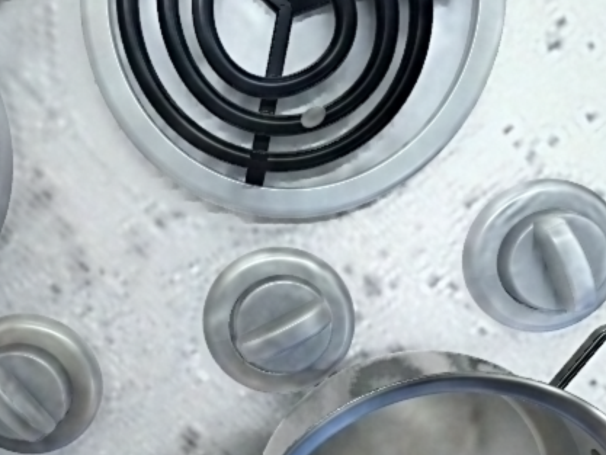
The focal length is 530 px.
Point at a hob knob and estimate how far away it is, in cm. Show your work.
Pixel: (561, 262)
Endpoints: (504, 238), (604, 280)
Span in the image = √((604 − 504)² + (280 − 238)²) = 108 px
Real span ≈ 3.5 cm
Depth = focal length × real span ÷ span in the image = 530 × 3.5 ÷ 108 = 17.2 cm
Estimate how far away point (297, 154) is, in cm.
16.4
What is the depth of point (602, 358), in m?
0.193
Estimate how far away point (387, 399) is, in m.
0.110
